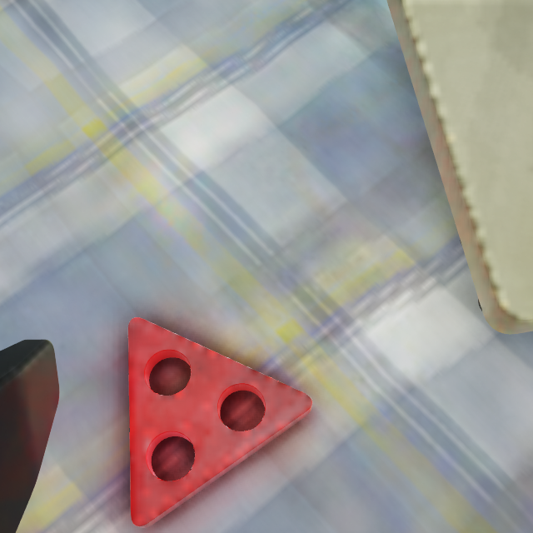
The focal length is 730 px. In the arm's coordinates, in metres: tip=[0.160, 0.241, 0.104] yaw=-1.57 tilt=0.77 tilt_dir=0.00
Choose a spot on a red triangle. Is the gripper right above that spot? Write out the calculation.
Red triangle: at (206, 428)
Where the gripper would land: (313, 452)
Gap right in the image ≈ -0.028 m
Gap up in the image ≈ 0.004 m
Image right, in the arm's axes = (cos(yaw), sin(yaw)) = (cos(-1.57), sin(-1.57)) = (0.001, -1.000)
Image up, in the arm's axes = (-sin(yaw), cos(yaw)) = (1.000, 0.001)
Move = gap right × image right + gap up × image up = -0.028 × (0.001, -1.000) + 0.004 × (1.000, 0.001) = (0.004, 0.028) m
Target = tip + move = (0.160, 0.241) + (0.004, 0.028) = (0.164, 0.269) m
Distance to move = √(0.004² + 0.028²) = 0.028 m
Lined up (within 0.02 m)? 0.028 ≥ 0.02, so no
